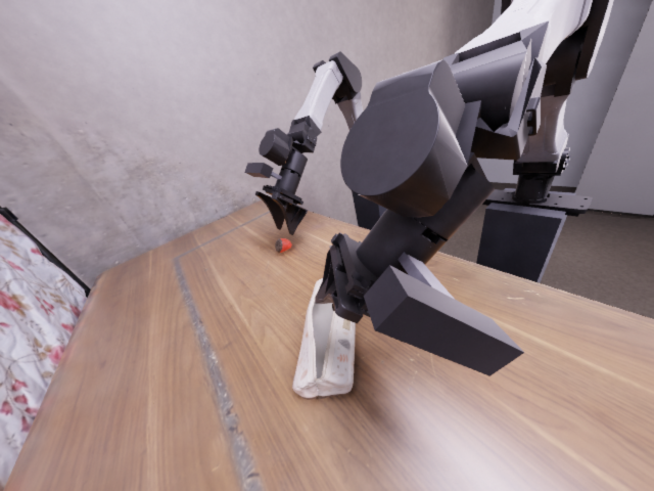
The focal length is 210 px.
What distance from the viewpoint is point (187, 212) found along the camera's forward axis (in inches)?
37.12

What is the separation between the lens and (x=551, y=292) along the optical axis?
12.72 inches

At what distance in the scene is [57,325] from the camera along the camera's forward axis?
0.518 meters

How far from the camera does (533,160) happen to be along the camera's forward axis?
0.440 m

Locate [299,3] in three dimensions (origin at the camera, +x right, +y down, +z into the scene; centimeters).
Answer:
(-12.4, -110.6, 96.4)

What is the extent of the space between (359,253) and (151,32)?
3.642ft

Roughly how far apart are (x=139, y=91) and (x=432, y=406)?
1190mm

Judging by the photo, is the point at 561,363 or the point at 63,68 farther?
the point at 63,68

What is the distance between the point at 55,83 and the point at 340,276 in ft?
3.556

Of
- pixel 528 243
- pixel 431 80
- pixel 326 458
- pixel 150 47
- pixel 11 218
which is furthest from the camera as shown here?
pixel 150 47

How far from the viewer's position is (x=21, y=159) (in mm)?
645

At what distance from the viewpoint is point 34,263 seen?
594mm

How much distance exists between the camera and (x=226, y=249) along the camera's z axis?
0.727 metres

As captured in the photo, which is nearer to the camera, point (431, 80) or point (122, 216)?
point (431, 80)

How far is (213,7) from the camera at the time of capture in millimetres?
798

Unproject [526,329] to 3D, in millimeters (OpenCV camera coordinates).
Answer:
(273, 115, 287)

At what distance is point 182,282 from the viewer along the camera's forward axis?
2.002 feet

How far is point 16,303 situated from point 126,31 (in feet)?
2.827

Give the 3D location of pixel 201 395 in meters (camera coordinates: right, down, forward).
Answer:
(-0.191, 0.228, 0.321)

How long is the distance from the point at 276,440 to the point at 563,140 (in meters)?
0.695

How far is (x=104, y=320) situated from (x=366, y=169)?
775 mm

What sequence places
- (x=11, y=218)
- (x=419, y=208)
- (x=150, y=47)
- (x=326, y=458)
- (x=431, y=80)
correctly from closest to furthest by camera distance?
(x=431, y=80) < (x=419, y=208) < (x=326, y=458) < (x=11, y=218) < (x=150, y=47)

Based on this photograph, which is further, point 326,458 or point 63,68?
point 63,68
